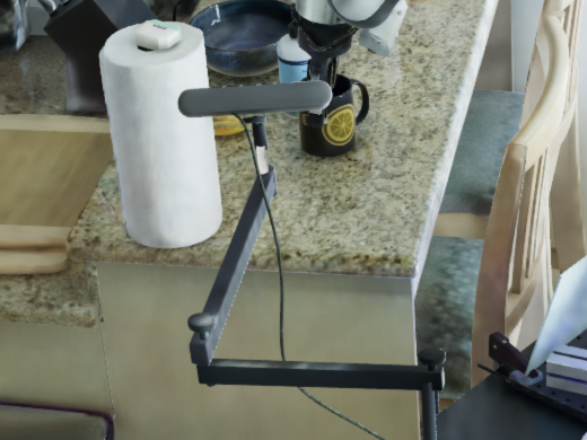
The camera depth at the cutting board at 47,262 is 2.89 metres.
The range from the camera to the paper towel roll at 181,173 is 2.65 metres.
Given the surface at 172,396 and the surface at 489,209, the farther one from the lens is the surface at 489,209.
Measured from the camera, the surface at 186,216 is 2.69 metres away.
Between the surface at 159,133 and the surface at 440,399, the nearer to the camera turns out to be the surface at 159,133.
Looking through the camera, the surface at 367,357 is about 2.79 metres away.
The segment joining the surface at 186,216 and the paper towel roll at 181,173 has a length of 0.07 metres.
The picture puts the surface at 534,7 at a depth of 3.74 metres.
